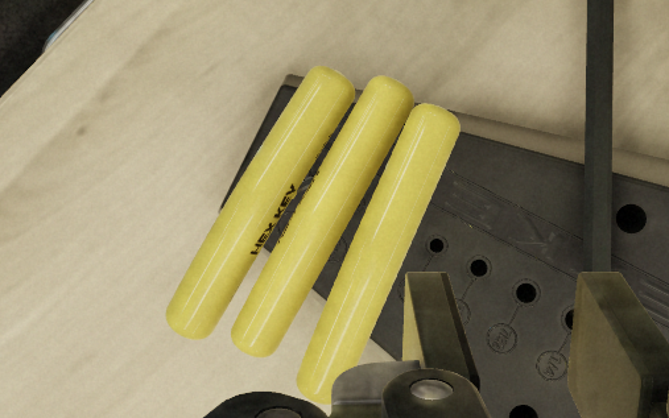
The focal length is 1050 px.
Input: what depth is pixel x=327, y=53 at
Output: Pixel x=327, y=53 sits about 0.377 meters away.
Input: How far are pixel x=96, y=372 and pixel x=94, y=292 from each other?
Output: Estimated: 0.030 meters.
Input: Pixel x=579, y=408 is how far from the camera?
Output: Somewhere near 0.166 meters.
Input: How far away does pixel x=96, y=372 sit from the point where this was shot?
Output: Around 0.391 meters.
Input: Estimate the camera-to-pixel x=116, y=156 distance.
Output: About 0.384 meters.
